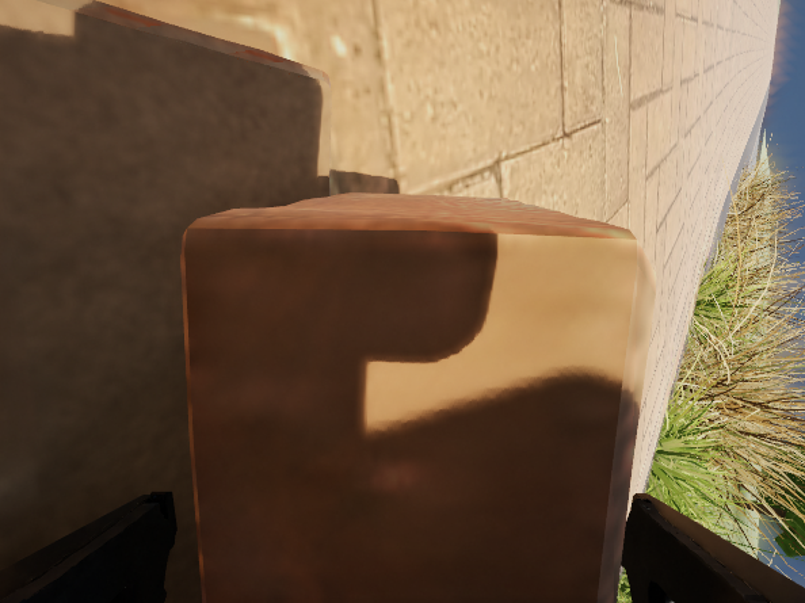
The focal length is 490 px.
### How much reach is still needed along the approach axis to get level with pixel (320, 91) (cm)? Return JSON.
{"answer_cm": 6.4}

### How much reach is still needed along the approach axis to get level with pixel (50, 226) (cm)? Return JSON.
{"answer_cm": 1.0}

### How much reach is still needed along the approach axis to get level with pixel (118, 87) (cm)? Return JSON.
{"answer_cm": 2.3}

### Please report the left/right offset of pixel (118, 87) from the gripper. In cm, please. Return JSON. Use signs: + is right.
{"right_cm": -4.9}

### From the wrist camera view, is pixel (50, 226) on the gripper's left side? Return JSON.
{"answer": true}

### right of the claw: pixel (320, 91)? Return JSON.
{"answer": false}

